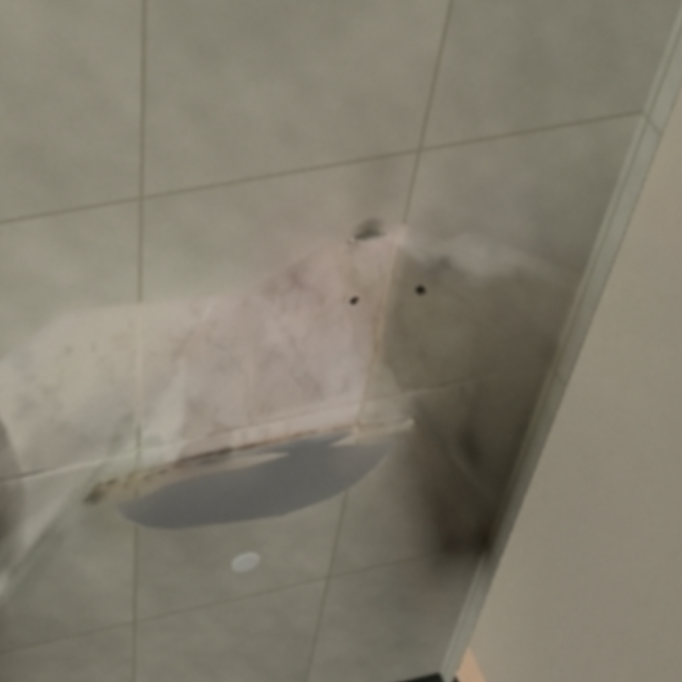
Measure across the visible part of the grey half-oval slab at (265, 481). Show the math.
Actual span ≈ 38.4 cm
Edges: (117, 512), (384, 458)
Span in the image = √((384 - 117)² + (512 - 458)²) = 272 px
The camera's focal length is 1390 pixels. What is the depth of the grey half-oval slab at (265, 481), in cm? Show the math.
Depth = focal length × actual span / span in the image = 1390 × 38.4 / 272 = 196.2 cm
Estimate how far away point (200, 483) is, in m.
1.86
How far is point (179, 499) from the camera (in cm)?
187.1
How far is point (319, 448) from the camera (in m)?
1.87
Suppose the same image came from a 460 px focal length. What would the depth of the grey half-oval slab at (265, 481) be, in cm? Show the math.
Depth = focal length × actual span / span in the image = 460 × 38.4 / 272 = 64.9 cm
